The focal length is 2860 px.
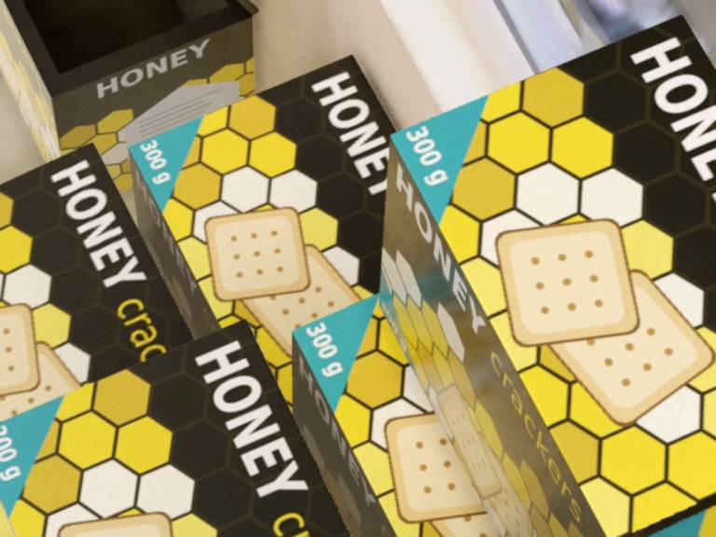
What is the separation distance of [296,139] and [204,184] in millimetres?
41

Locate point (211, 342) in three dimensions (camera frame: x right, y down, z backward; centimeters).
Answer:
(-5.0, 2.5, -96.7)

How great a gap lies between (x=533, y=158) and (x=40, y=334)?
318 mm

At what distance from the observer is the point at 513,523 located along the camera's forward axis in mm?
907

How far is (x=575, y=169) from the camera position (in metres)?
0.852

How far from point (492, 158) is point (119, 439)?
180 millimetres

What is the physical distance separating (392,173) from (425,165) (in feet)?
0.072

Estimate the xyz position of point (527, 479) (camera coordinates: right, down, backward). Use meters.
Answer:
(0.051, 0.064, -0.865)

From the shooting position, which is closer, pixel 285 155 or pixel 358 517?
pixel 358 517

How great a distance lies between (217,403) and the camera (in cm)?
95.7

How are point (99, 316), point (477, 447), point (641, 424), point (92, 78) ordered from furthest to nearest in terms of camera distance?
point (92, 78) → point (99, 316) → point (477, 447) → point (641, 424)

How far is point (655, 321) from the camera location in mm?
831

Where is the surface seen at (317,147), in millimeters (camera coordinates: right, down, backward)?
(-16, -48, -1139)

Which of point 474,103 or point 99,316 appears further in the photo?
point 99,316

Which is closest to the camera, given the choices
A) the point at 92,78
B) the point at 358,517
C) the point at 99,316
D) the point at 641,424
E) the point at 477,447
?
the point at 641,424

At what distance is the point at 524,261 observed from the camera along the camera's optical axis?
2.751 ft

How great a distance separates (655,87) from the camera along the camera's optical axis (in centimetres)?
86.4

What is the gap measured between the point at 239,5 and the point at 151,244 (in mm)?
169

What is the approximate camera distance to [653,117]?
0.860m

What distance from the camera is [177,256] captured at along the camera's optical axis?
1132mm

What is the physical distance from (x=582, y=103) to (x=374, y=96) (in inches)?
11.63

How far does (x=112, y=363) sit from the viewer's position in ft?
3.624

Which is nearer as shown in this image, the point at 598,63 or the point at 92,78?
the point at 598,63
